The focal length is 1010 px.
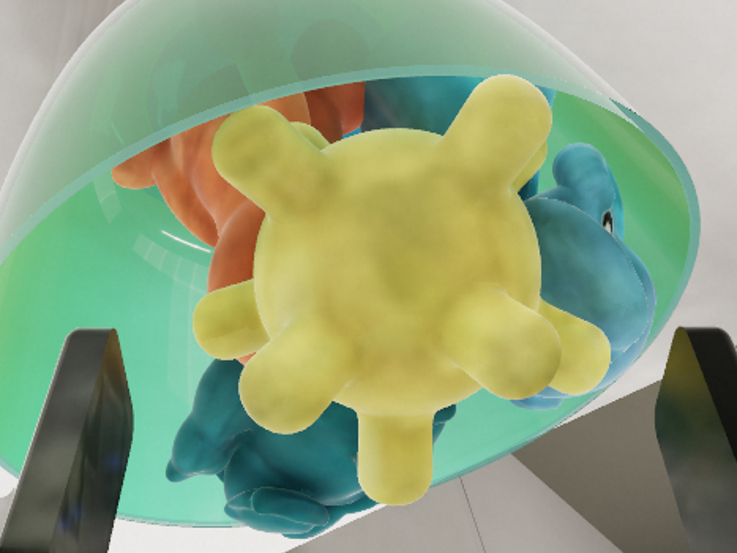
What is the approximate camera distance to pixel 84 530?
4.80 inches

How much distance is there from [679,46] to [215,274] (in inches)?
5.98

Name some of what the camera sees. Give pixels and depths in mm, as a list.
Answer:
- yellow knobbed toy [400, 278]: 147 mm

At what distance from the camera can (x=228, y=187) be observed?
21.8 centimetres

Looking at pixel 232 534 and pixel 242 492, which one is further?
pixel 232 534

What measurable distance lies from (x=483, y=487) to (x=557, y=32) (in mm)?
1701

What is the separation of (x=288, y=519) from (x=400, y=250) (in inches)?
3.90

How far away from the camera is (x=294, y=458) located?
0.224 m

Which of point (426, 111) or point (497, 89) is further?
point (426, 111)

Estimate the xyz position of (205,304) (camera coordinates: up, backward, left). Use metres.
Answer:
(-0.005, -0.180, 0.029)

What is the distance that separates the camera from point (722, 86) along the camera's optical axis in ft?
0.978

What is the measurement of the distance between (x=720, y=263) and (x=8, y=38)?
26.4 cm

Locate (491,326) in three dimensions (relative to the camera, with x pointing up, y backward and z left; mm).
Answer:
(-7, -140, -17)

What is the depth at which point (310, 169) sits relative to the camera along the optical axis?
0.500 feet

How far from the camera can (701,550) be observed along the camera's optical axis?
0.427 feet

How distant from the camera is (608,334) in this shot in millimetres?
186

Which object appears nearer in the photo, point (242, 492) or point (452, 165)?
point (452, 165)

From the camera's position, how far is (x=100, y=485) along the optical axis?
0.129 meters
